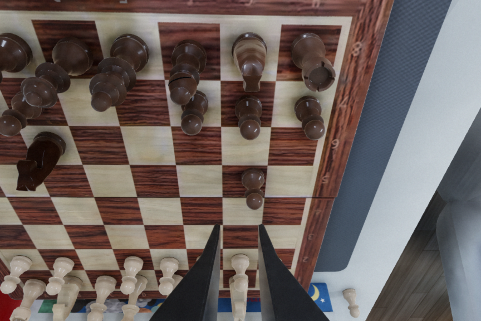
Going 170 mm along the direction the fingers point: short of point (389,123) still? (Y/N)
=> N
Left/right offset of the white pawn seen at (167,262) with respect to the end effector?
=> 60 mm left
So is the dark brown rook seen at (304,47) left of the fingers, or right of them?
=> right
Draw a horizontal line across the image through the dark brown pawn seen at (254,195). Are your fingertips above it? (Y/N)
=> N
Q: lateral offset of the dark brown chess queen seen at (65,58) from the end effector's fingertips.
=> 83 mm left
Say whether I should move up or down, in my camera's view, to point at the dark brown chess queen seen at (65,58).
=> up
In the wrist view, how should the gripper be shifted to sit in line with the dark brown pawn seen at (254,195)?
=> 9 mm right; 11 mm up
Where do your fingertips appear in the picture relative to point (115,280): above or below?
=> above
